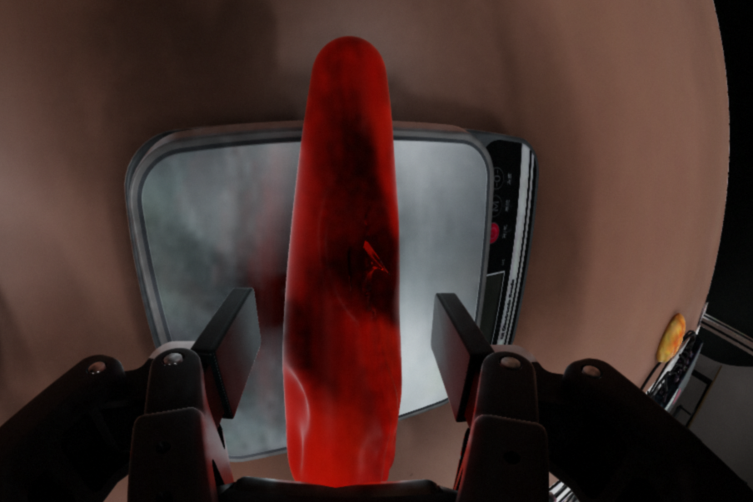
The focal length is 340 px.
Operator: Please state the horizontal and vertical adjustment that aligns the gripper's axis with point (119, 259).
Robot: The gripper should go 10.3 cm left and 1.4 cm up.
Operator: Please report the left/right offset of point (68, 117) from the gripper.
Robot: That's 12.0 cm left.
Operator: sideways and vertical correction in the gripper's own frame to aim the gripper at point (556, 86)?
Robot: To center point (556, 86) on the tool axis, the gripper moves 14.2 cm right and 11.1 cm up.
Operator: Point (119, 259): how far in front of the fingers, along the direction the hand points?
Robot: That'd be 2.2 cm.
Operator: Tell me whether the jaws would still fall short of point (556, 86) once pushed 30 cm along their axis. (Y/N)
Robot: N
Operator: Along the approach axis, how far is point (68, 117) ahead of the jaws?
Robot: About 1.6 cm, forward only.
